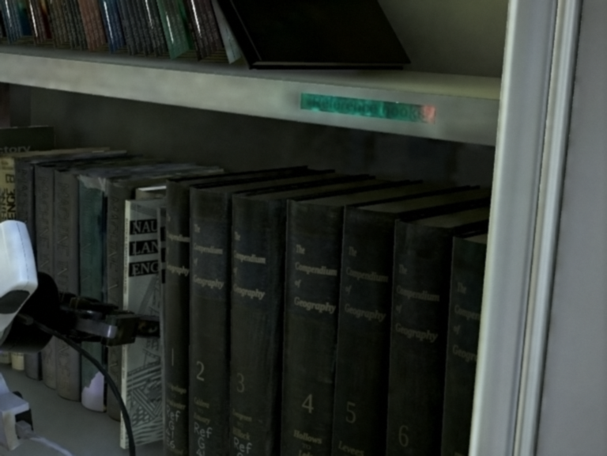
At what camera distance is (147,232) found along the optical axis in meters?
0.906

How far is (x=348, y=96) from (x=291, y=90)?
48 mm

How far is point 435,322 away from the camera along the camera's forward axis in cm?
65.2

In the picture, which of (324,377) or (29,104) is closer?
(324,377)

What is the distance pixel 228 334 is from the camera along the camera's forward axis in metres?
0.785

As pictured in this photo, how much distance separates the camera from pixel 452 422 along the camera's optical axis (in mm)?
639

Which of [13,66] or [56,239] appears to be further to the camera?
[56,239]

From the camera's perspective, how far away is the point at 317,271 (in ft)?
2.350

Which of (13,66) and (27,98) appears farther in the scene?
(27,98)

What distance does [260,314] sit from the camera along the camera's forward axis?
75.2cm

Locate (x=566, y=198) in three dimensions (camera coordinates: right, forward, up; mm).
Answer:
(101, 362, 11)

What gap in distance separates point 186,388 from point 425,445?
0.251 meters

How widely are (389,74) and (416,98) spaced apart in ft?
0.830

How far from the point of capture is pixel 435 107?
1.775 feet

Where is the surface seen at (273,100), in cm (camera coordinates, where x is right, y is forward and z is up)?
(-2.0, 62.6, 8.4)

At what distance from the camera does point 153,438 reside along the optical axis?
0.950 meters

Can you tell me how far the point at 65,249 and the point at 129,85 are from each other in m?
0.353
